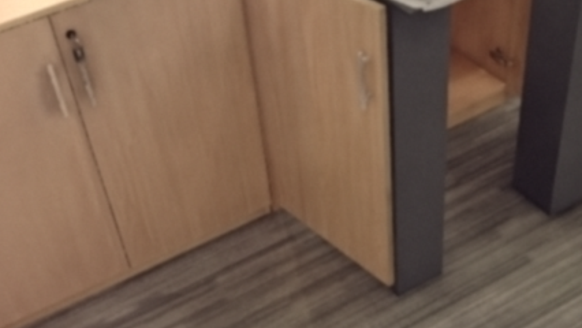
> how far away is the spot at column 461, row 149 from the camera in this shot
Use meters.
I'd estimate 2.41 metres.
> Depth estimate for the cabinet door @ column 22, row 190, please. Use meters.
The cabinet door @ column 22, row 190 sits about 1.76 metres away.
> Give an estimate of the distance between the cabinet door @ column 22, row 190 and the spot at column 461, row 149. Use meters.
Somewhere around 1.33 metres.
